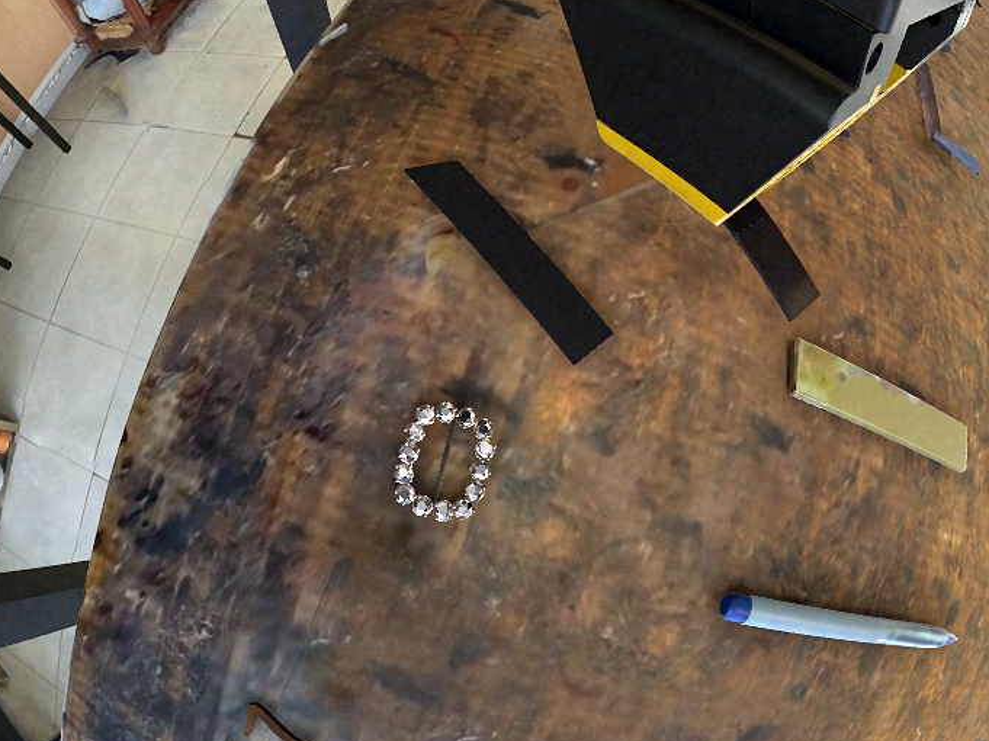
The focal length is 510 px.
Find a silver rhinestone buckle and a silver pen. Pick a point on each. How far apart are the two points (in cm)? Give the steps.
Silver rhinestone buckle: at (468, 414), depth: about 13.7 cm
Silver pen: at (761, 615), depth: about 12.1 cm
Offset in the image plane: about 10.4 cm
Depth offset = 13.7 - 12.1 = 1.6 cm
Distance = sqrt(offset in the image plane^2 + depth offset^2) = sqrt(10.4^2 + 1.6^2) = 10.5 cm
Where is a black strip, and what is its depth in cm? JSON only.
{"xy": [776, 256], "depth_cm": 11.5}
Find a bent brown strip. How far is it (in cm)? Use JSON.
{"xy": [249, 730], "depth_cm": 12.2}
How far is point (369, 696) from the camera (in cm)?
12.7
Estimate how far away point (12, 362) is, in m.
1.00
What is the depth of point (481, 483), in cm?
13.5
